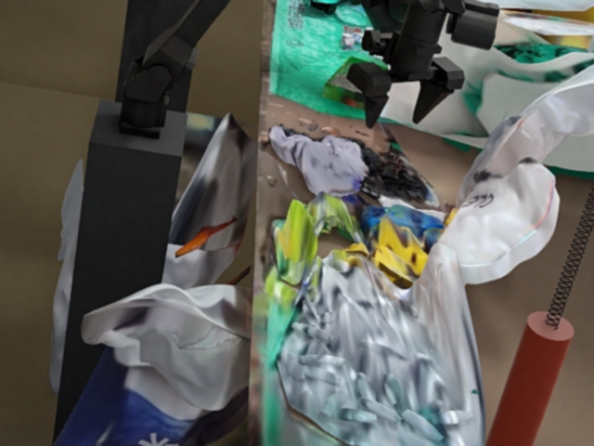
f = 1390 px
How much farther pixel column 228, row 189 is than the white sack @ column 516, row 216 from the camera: 2ft.
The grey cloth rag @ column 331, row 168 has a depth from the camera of 7ft.
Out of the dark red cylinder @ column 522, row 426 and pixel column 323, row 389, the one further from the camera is pixel column 323, row 389.
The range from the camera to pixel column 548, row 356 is 4ft.
